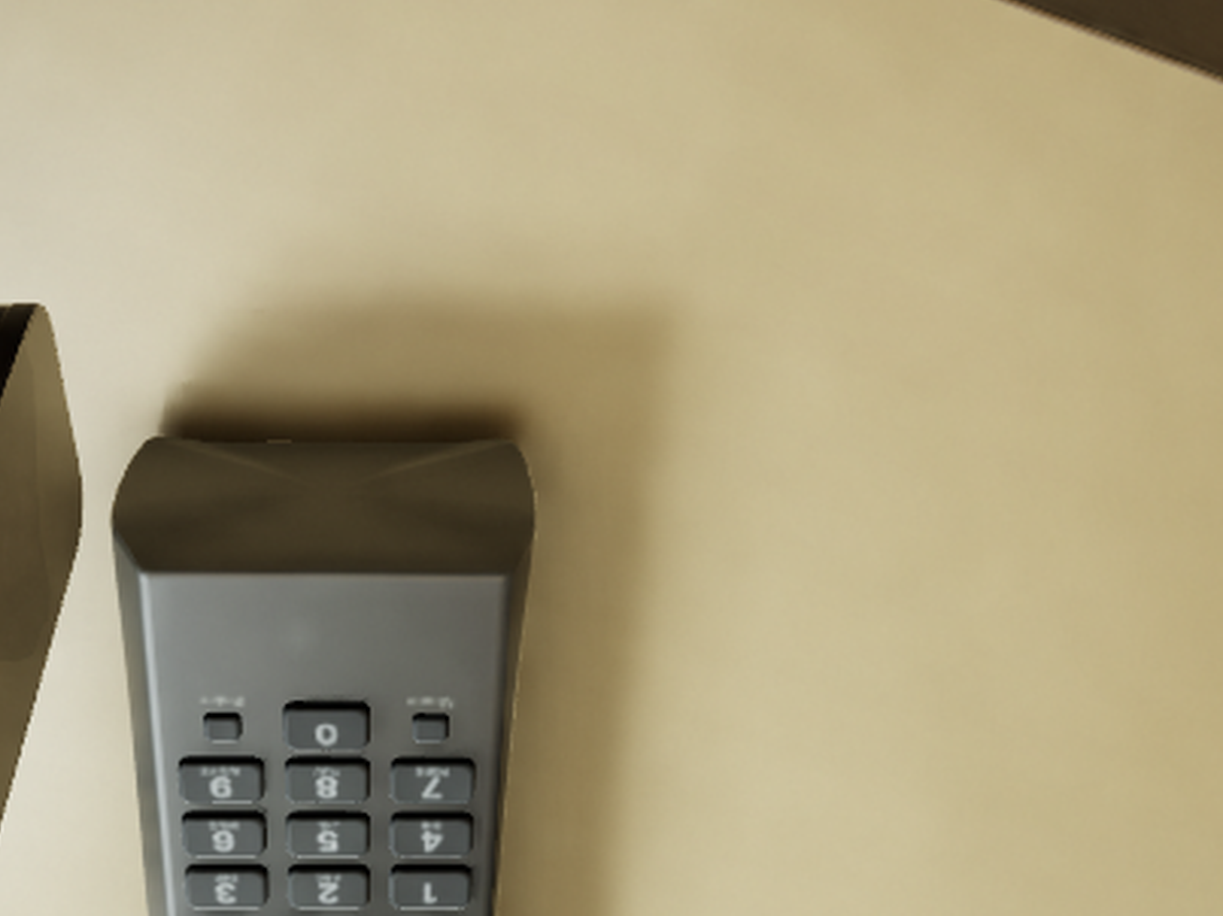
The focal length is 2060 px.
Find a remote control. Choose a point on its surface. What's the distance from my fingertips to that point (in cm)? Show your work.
Where the fingertips would meet: at (651, 291), depth: about 15.9 cm
Remote control: at (365, 605), depth: about 24.7 cm
Forward = object depth - fingertip depth = 24.7 - 15.9 = 8.8 cm
Right of the fingertips: about -3.1 cm
Down from the fingertips: about 4.3 cm
Distance = sqrt(forward^2 + right^2 + down^2) = sqrt(8.8^2 + (-3.1)^2 + 4.3^2) = 10.3 cm
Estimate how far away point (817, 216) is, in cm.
25.3
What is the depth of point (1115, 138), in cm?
25.0
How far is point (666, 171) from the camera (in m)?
0.250
